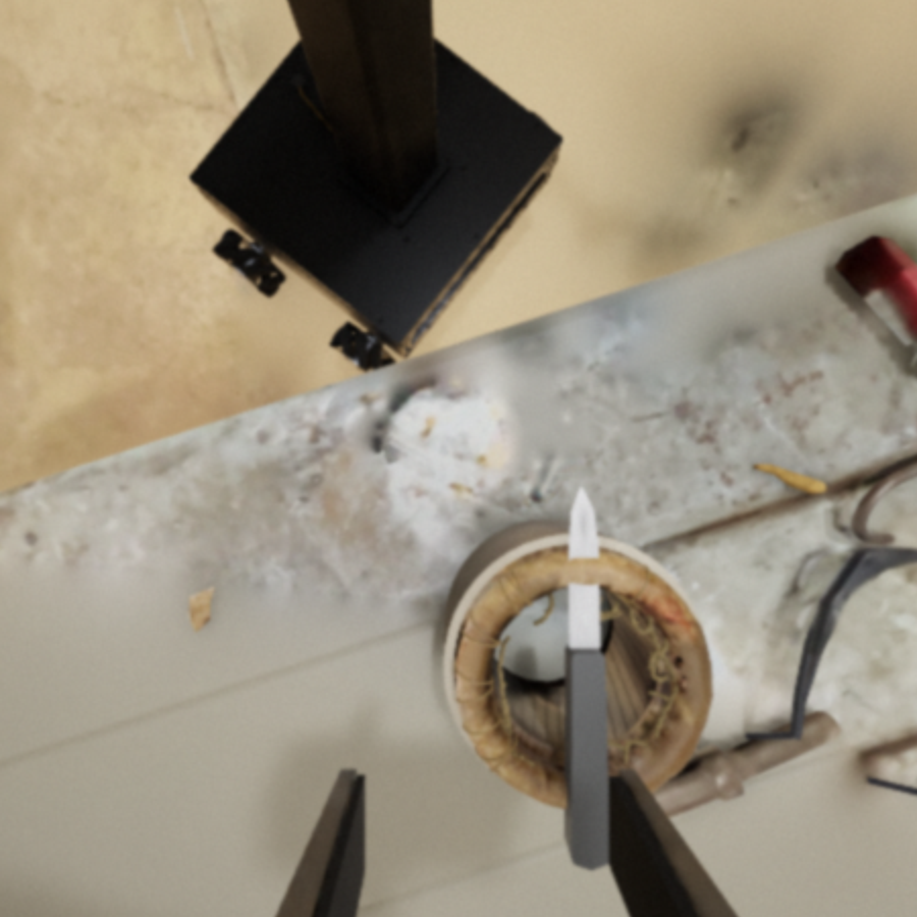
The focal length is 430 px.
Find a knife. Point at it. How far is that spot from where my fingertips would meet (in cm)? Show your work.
Where the fingertips would meet: at (488, 818), depth ≈ 10.9 cm
Knife: at (583, 761), depth ≈ 20.2 cm
Ahead = object depth - fingertip depth = 20.2 - 10.9 = 9.3 cm
Right of the fingertips ≈ 5.3 cm
Down from the fingertips ≈ 5.1 cm
Straight-line distance = √(ahead² + right² + down²) = √(9.3² + 5.3² + 5.1²) = 11.9 cm
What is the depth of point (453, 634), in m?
0.230
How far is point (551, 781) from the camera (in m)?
0.210
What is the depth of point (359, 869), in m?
0.101
